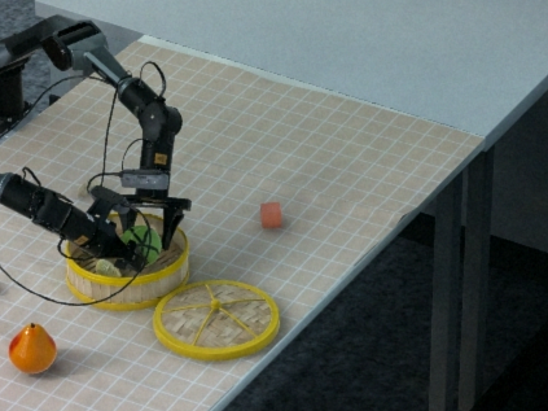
Less than 3 m from the camera: is that where the yellow rimmed steamer lid seen at 200,335 is?
A: No
B: Yes
A: No
Depth ordering question: the surface at 481,394 in front of the surface at 204,262 relative to the camera?
A: No
B: Yes
A: No
What's the distance to the surface at 192,141 from the camera position?
A: 8.56 m
B: 4.94 m
B: 4.94 m
Give me the depth of the surface at 45,141.
A: 3.49 m
B: 4.94 m
B: 4.94 m
How far does the surface at 422,191 lie from the point of view of this shot?
A: 10.21 m
B: 2.25 m
C: 4.79 m
D: 1.05 m
C: 4.79 m
